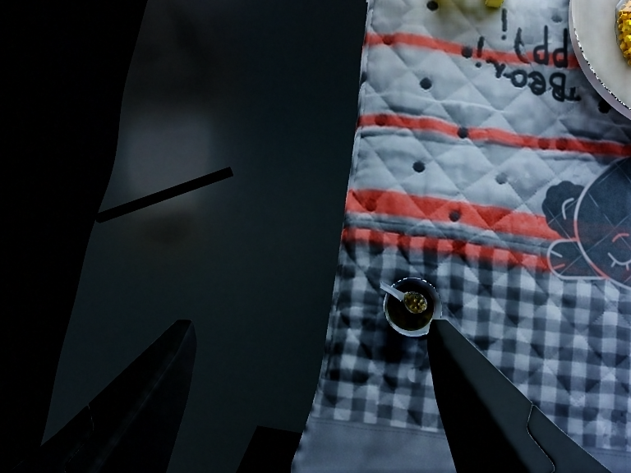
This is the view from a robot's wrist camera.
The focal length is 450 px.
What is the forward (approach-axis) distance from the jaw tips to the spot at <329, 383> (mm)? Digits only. 123
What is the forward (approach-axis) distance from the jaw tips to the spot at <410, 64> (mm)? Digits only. 289
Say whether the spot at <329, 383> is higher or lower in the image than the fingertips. lower
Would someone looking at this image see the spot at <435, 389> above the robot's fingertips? no
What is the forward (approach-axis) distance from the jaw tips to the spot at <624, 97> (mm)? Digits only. 268
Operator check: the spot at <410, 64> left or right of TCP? right
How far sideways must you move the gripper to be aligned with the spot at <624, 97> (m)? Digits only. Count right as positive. 0.248
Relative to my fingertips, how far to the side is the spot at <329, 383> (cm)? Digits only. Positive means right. 1.1
